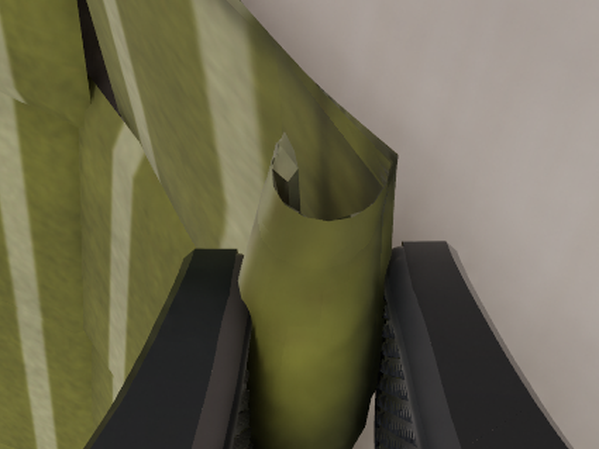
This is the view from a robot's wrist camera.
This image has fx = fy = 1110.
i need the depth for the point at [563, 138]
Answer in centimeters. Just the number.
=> 16.2
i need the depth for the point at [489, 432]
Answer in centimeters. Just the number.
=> 7.8
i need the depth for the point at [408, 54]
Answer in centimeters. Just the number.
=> 16.3
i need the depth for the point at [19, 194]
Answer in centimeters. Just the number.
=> 22.0
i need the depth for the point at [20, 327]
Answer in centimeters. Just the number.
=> 25.9
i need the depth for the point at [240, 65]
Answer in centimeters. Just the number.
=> 11.2
